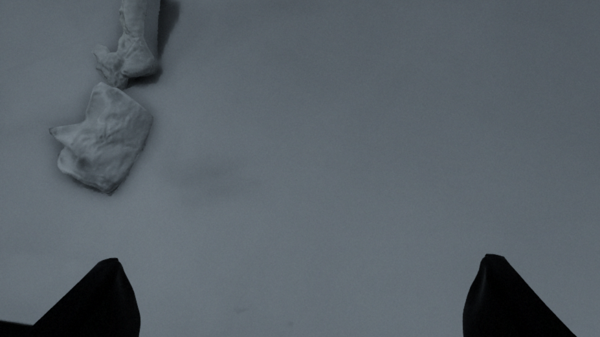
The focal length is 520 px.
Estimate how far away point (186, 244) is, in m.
0.342
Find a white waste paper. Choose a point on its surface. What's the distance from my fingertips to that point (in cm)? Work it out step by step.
Where the fingertips would meet: pixel (302, 287), depth ≈ 12.2 cm
White waste paper: pixel (101, 156), depth ≈ 33.7 cm
Ahead = object depth - fingertip depth = 33.7 - 12.2 = 21.5 cm
Right of the fingertips ≈ -14.2 cm
Down from the fingertips ≈ -6.0 cm
Distance = √(ahead² + right² + down²) = √(21.5² + (-14.2)² + (-6.0)²) = 26.5 cm
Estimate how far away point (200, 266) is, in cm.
33.8
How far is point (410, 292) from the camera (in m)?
0.342
